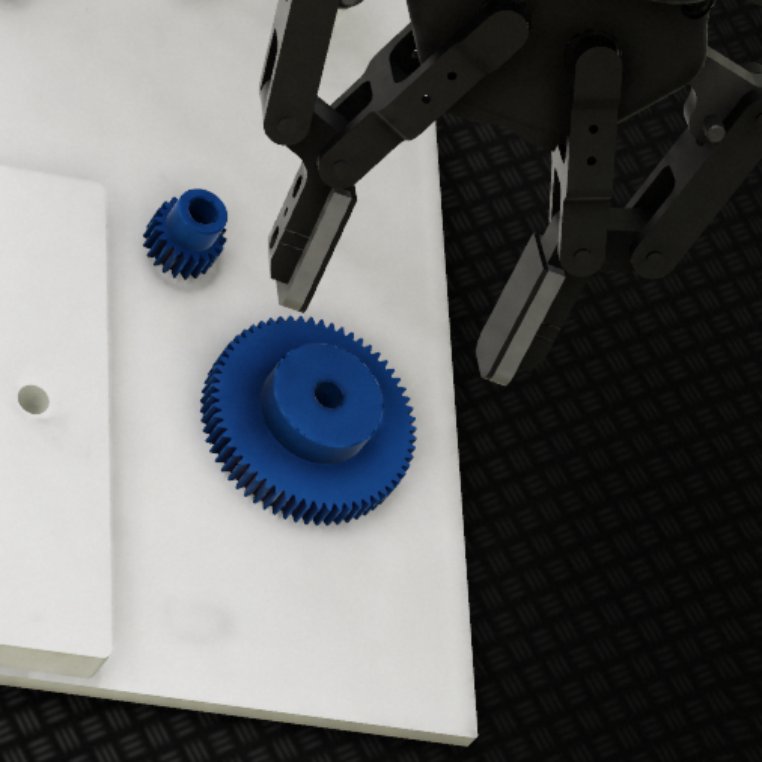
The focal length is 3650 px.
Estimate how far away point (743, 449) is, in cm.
110.3
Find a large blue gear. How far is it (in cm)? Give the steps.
Pixel: (329, 402)
Endpoints: (218, 357), (397, 484)
Span in pixels = √((397 - 218)² + (484 - 357)²) = 219 px
Physical span ≈ 6.2 cm
Distance from the camera = focal length · physical span / span in pixels = 3650 · 6.2 / 219 = 103.3 cm
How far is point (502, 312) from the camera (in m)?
0.985
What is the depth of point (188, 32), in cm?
109.8
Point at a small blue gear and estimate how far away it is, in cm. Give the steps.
Pixel: (201, 211)
Endpoints: (162, 270), (213, 194)
Span in pixels = √((213 - 162)² + (270 - 194)²) = 92 px
Physical span ≈ 2.7 cm
Distance from the camera = focal length · physical span / span in pixels = 3650 · 2.7 / 92 = 107.1 cm
